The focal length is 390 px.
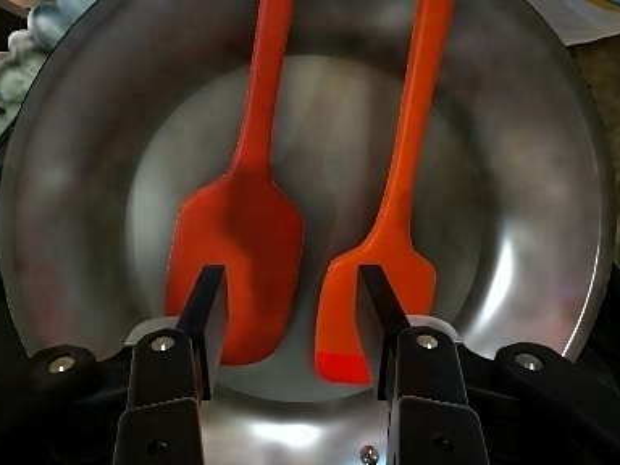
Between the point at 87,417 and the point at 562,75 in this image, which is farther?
the point at 562,75

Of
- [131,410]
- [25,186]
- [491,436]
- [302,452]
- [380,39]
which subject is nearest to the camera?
[131,410]

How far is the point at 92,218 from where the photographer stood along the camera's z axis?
0.226m

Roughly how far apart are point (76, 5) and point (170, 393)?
30.5 centimetres

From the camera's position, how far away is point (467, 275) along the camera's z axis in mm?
261

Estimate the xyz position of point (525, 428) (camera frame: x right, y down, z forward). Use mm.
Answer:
(42, 39, 80)

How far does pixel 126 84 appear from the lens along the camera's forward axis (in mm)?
203

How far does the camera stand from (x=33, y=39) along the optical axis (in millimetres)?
272

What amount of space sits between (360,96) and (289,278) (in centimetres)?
11.4

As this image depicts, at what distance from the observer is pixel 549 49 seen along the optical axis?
188mm

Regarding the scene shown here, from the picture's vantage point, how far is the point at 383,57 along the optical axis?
8.81 inches

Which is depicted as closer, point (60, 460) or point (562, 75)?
point (60, 460)

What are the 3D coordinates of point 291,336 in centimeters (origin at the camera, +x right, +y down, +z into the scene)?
(-1.3, 6.9, 26.1)

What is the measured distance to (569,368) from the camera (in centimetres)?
7.9

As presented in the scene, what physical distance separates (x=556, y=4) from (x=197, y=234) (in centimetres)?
24.0

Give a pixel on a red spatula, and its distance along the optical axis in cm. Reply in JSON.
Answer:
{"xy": [249, 213], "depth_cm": 21.2}

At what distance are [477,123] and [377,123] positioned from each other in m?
0.057

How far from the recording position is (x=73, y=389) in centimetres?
7.1
